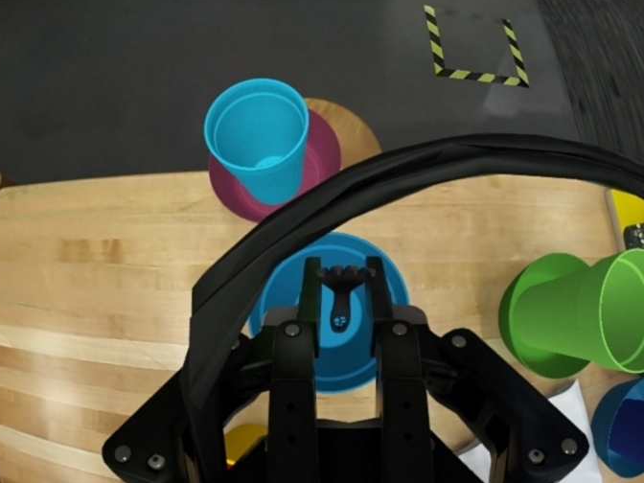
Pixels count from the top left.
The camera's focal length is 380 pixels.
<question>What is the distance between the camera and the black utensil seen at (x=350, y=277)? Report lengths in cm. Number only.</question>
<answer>17.6</answer>
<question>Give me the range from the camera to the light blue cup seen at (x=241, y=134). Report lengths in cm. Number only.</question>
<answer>31.2</answer>
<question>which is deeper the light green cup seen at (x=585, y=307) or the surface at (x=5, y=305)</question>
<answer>surface at (x=5, y=305)</answer>
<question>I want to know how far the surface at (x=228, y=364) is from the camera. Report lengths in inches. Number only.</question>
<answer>4.1</answer>
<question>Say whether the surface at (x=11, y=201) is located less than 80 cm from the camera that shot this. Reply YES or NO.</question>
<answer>YES</answer>
